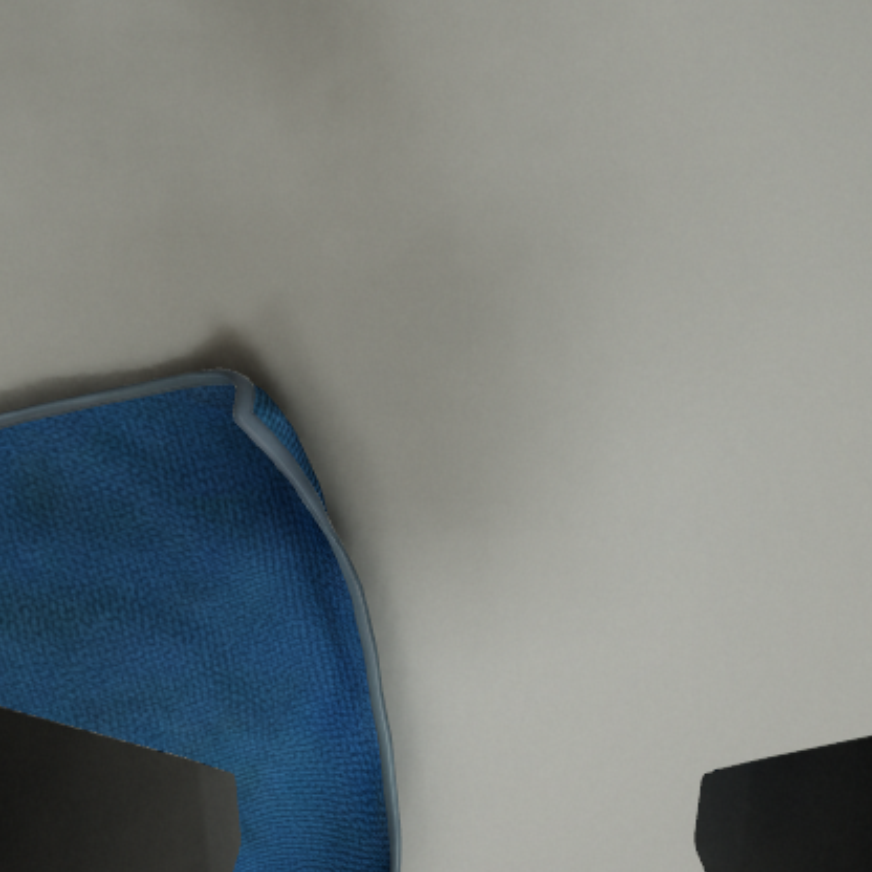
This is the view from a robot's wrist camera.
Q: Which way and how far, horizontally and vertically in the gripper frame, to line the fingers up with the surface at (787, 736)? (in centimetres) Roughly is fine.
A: right: 10 centimetres / down: 7 centimetres
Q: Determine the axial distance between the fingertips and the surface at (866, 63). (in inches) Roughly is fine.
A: 5 inches
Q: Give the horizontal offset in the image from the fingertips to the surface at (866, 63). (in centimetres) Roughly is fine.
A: right: 10 centimetres
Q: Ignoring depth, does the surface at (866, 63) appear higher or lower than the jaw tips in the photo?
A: higher
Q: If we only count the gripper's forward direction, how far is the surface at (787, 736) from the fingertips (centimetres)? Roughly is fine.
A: 11 centimetres
